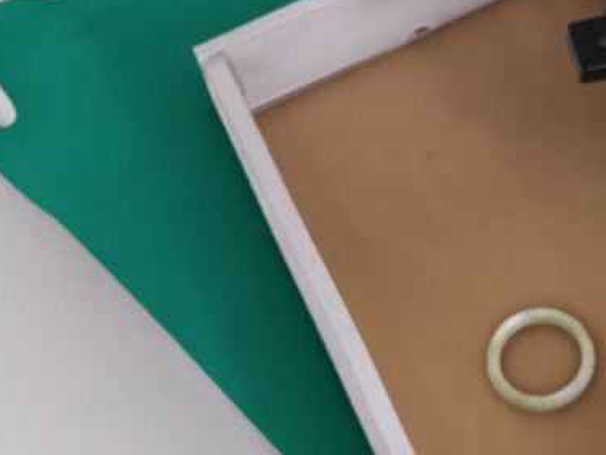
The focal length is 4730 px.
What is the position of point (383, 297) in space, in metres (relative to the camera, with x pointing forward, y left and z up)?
(3.582, -0.061, -0.053)

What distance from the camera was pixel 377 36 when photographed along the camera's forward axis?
363.0cm

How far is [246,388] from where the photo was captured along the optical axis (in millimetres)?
3573

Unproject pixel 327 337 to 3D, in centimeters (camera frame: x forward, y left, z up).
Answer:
(352.0, -1.8, -8.2)

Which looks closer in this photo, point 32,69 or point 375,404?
point 375,404

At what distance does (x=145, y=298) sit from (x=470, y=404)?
0.877 ft

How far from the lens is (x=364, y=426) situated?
3.520m

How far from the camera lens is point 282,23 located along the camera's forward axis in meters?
3.564

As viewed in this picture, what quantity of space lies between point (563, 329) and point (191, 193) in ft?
1.022

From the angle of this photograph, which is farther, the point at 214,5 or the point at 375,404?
the point at 214,5

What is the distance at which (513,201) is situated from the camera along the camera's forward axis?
3.598 m

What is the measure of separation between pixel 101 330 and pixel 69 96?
7.73 inches

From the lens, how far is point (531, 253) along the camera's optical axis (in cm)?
358.0

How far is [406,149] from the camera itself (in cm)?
362.5

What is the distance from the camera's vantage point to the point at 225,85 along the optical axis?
139.90 inches

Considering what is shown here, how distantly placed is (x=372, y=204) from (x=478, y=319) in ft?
0.414
